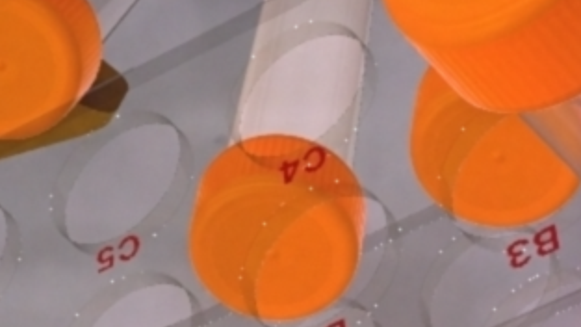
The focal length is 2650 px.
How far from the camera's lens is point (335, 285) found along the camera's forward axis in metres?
0.321

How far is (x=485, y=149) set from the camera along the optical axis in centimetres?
30.8

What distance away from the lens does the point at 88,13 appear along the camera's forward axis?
0.337m

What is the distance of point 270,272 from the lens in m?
0.321

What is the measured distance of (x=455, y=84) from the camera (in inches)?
8.34

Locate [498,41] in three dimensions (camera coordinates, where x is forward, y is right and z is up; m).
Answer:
(0.203, 0.016, 0.009)

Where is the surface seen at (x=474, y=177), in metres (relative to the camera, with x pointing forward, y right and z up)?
(0.310, 0.021, -0.002)

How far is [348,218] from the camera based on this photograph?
0.317m

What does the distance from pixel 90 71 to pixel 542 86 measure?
137 mm

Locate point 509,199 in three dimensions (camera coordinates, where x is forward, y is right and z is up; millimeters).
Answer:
(311, 26, -4)

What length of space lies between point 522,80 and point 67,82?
13.3 cm

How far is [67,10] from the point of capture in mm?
332

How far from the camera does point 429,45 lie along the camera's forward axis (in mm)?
206

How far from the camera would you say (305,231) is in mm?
318
